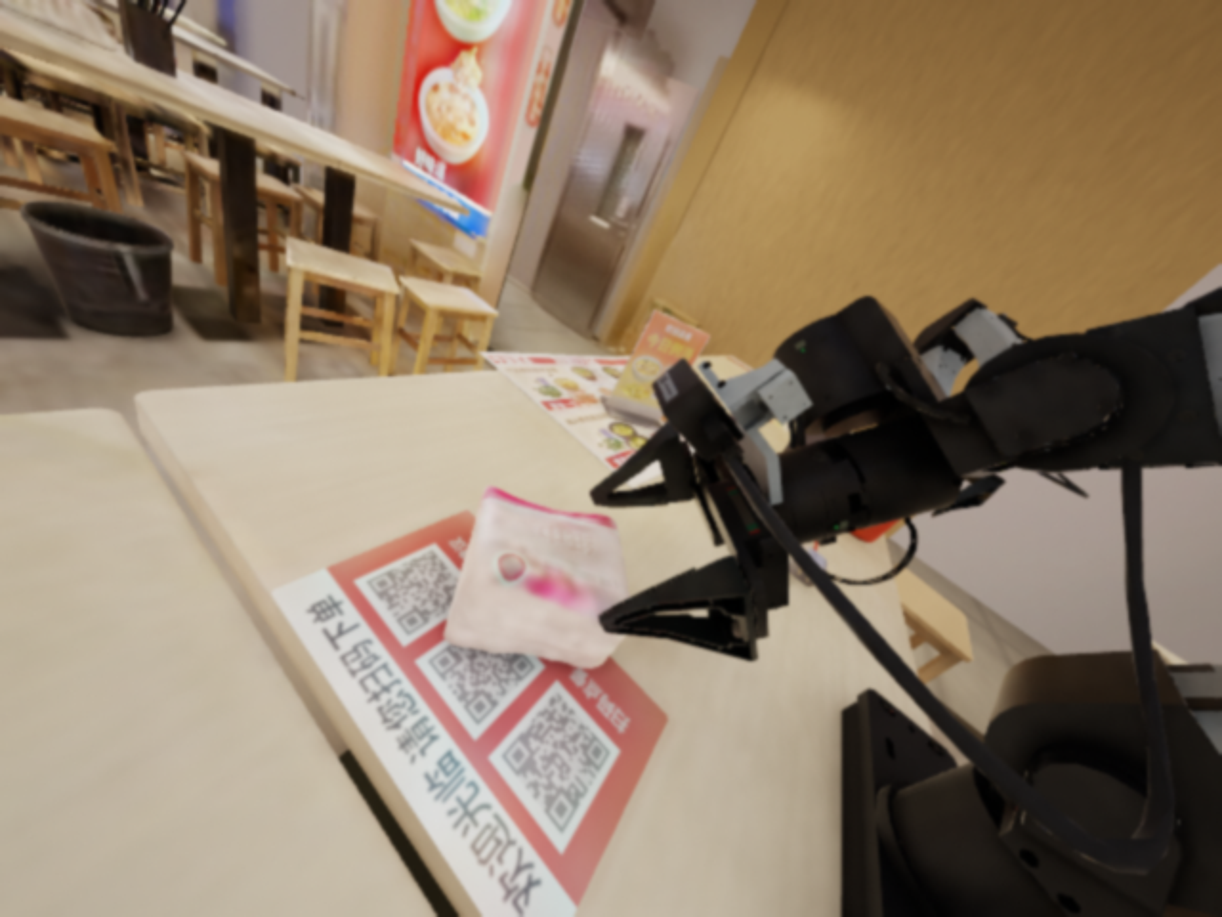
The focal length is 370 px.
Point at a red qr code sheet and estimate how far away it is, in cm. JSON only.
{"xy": [529, 807], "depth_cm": 17.0}
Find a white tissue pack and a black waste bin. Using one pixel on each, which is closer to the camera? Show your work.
White tissue pack: at (529, 554), depth ≈ 20.4 cm
Black waste bin: at (104, 260), depth ≈ 107.4 cm
Compare the depths: 20.4 < 107.4
Closer to the camera: white tissue pack
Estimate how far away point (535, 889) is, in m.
0.15
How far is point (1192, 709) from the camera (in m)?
0.13
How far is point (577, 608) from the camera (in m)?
0.20
